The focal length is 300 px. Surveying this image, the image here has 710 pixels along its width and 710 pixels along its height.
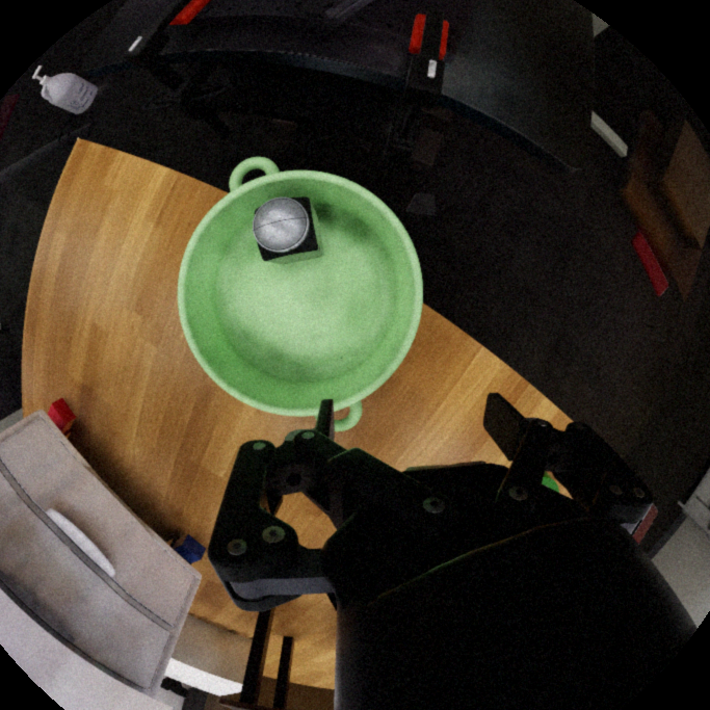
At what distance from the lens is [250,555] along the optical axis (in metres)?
0.057

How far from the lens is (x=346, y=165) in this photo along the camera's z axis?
82.9cm

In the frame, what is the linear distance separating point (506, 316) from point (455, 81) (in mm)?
909

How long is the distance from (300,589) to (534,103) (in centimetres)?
37.2

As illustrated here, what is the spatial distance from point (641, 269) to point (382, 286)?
59.89 inches

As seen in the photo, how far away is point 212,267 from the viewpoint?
0.197m

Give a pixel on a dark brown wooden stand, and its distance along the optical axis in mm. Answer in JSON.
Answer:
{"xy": [263, 635], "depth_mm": 270}

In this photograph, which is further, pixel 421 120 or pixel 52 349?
pixel 421 120

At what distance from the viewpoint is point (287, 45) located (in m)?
0.163

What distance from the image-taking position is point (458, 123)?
785 millimetres

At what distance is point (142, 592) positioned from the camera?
0.167 m

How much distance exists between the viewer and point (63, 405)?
239 mm

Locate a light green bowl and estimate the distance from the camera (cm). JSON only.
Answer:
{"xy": [270, 325], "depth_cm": 22.7}

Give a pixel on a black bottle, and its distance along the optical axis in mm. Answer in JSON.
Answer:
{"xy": [297, 222], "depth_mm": 144}

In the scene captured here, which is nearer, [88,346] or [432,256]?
[88,346]

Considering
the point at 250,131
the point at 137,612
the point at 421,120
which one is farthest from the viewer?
the point at 250,131

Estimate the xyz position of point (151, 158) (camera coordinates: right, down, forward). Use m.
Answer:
(-0.741, -0.748, 0.773)

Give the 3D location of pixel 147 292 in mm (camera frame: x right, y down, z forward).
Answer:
(-183, -58, 219)

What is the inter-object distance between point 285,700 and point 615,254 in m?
1.705

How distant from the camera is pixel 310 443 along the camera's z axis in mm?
105
